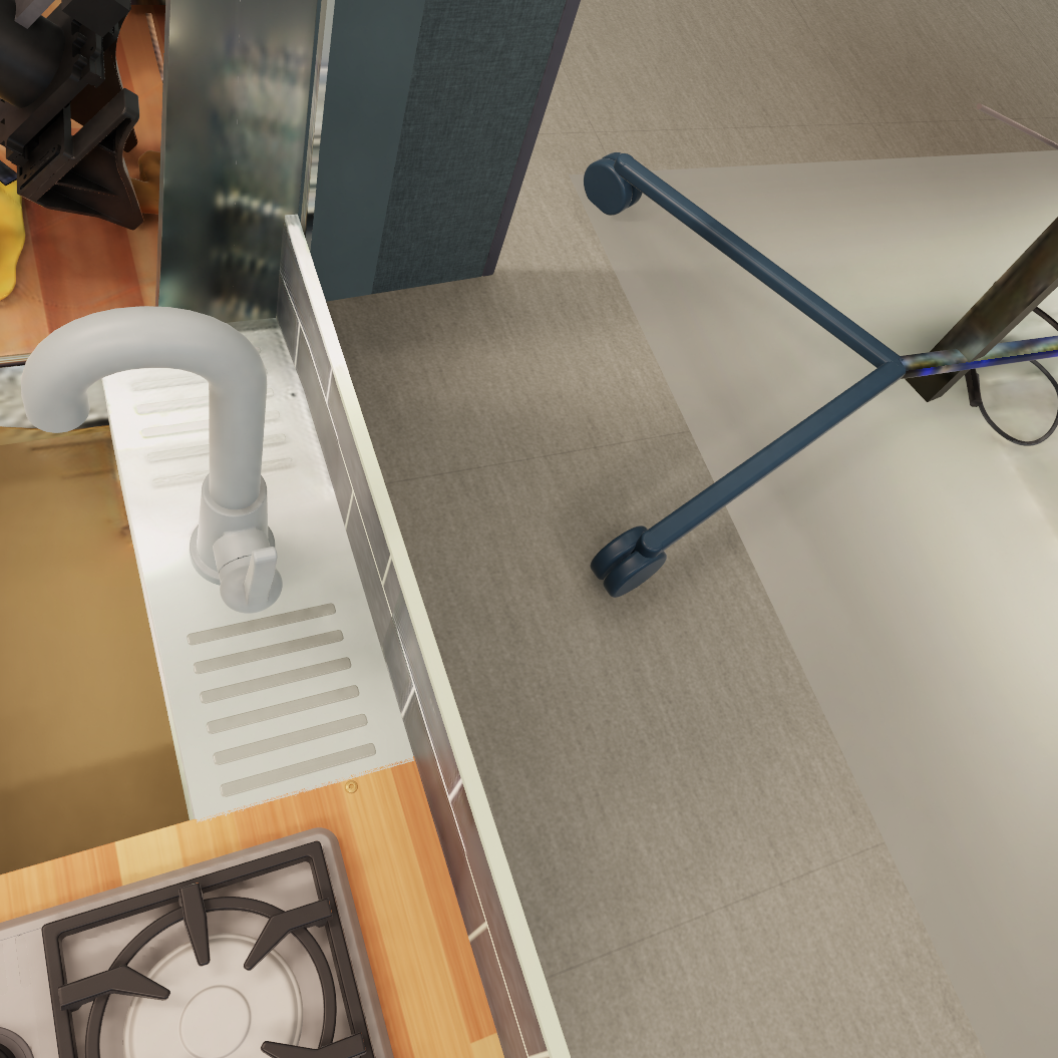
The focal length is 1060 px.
Operator: which one is more distant the tap lever or the tap spout
Robot: tap lever
Operator: Can I get the width of the tap lever (m)?
Robot: 0.033
Operator: What's the spatial distance between the tap spout seen at (63, 359) and the tap lever seen at (237, 588) (m)?
Robot: 0.176
